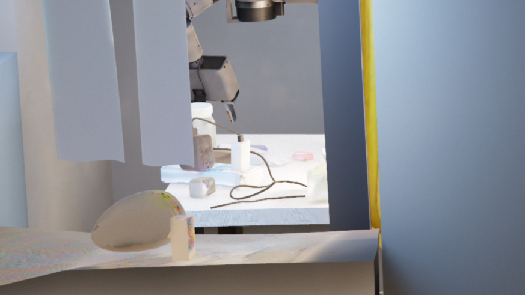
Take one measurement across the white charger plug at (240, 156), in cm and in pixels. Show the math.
Actual size ≈ 7.0 cm
Opposite edges: (240, 134), (240, 171)
Size in pixels = 171 - 134 = 37 px
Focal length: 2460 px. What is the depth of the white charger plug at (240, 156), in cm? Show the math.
Distance = focal length × actual size / size in pixels = 2460 × 7.0 / 37 = 465.4 cm
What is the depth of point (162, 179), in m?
4.695
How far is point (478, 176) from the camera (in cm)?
416.0
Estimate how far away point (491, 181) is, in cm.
416.0
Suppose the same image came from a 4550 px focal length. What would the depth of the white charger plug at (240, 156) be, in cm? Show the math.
Distance = focal length × actual size / size in pixels = 4550 × 7.0 / 37 = 860.8 cm
